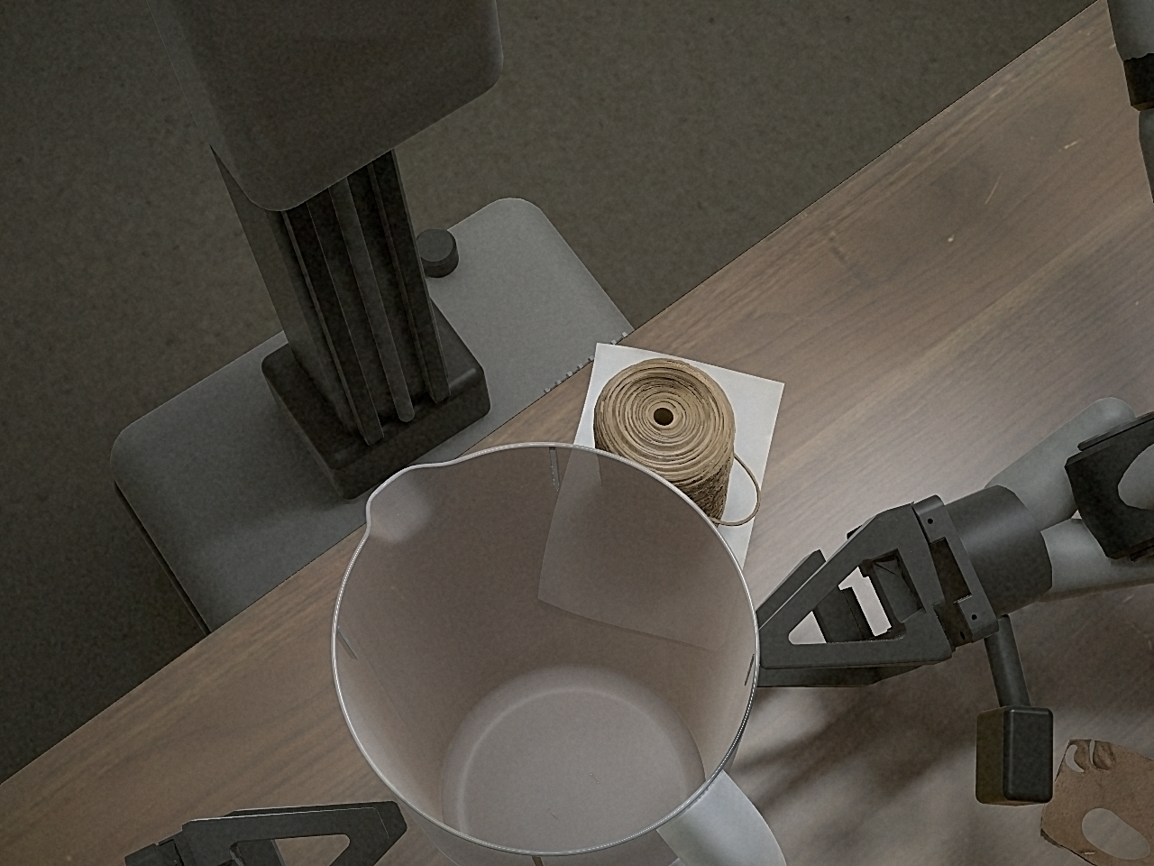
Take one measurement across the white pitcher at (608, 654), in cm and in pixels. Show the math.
Actual size: about 16.7 cm
Opposite edges: (331, 654), (760, 654)
Size in pixels = 760 - 331 = 429 px
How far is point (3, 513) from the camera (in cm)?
202.5
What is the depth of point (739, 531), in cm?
106.0
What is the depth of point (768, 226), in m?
2.115
